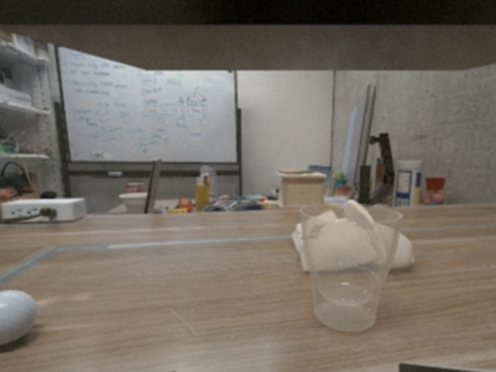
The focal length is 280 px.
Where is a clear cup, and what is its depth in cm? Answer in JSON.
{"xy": [334, 249], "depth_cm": 23.4}
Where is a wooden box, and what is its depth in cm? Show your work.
Pixel: (292, 193)
Edges: (279, 189), (323, 190)
Size in the image = sqrt((323 - 279)^2 + (190 - 189)^2) = 44 px
Actual size: about 14.3 cm
Depth = focal length * actual size / size in the image = 280 * 14.3 / 44 = 91.0 cm
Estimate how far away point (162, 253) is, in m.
0.455
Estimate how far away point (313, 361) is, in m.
0.223
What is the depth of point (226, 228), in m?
0.617
